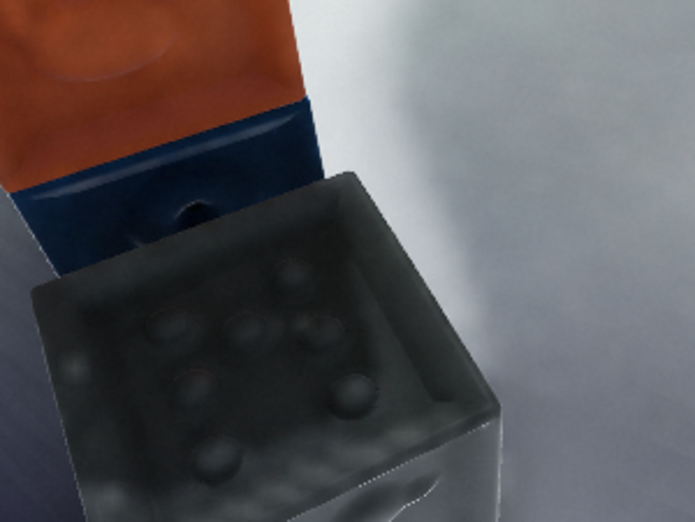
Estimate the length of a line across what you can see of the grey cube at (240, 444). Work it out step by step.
Physical span ≈ 5.4 cm
Endpoints: (83, 503), (472, 358)
Apparent span = sqrt((472 - 83)^2 + (503 - 358)^2) = 415 px
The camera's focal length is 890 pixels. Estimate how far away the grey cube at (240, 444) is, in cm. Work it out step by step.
Depth = focal length * physical span / apparent span = 890 * 5.4 / 415 = 11.6 cm
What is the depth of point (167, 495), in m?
0.120
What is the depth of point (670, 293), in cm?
20.4
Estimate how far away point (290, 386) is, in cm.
13.0
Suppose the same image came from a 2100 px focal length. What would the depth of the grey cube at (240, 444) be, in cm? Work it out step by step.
Depth = focal length * physical span / apparent span = 2100 * 5.4 / 415 = 27.3 cm
